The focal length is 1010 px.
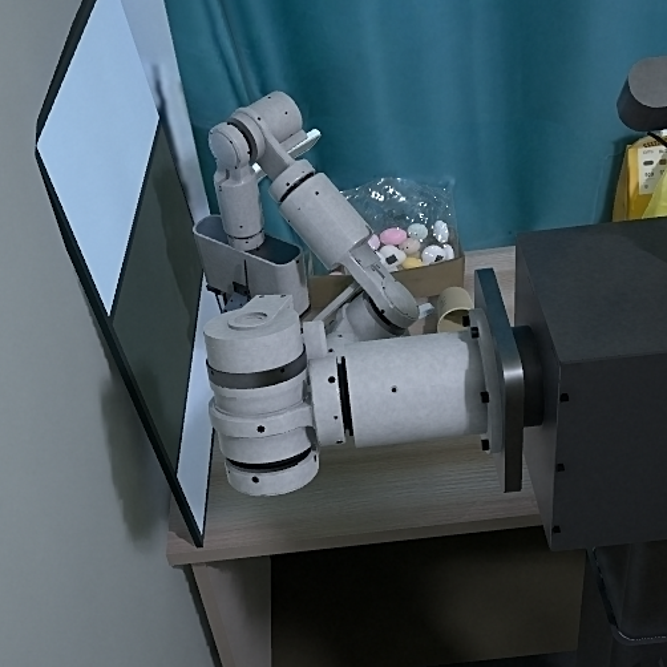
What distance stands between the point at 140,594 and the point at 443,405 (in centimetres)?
53.1

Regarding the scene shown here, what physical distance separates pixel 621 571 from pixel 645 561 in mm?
61

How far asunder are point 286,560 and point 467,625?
1.394ft

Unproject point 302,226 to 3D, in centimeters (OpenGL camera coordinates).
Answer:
(-3.6, 12.5, -117.9)

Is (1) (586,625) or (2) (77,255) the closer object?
(2) (77,255)

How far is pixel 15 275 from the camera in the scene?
881 millimetres

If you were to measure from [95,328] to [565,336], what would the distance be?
0.56 m

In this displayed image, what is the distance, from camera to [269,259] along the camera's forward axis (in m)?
1.25

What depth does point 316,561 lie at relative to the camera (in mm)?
2242

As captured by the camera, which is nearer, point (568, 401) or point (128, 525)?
point (568, 401)

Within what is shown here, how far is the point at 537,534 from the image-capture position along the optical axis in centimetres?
223.5

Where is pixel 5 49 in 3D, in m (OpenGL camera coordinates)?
(-0.300, 0.259, -0.921)

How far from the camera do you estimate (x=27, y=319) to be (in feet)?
2.95

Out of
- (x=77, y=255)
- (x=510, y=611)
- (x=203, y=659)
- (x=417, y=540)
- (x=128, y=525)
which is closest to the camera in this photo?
(x=77, y=255)

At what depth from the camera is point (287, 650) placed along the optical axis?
6.829ft

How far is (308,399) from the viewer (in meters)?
0.88

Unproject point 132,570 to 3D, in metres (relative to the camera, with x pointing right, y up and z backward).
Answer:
(-0.233, -0.274, -1.177)

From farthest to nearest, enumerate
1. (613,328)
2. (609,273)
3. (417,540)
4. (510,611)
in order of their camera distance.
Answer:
(417,540)
(510,611)
(609,273)
(613,328)

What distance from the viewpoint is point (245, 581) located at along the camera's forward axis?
71.45 inches

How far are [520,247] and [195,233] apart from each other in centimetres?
53.8

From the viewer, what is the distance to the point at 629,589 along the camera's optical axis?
1.02 meters

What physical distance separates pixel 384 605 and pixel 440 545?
194 millimetres

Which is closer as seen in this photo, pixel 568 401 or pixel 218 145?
pixel 568 401
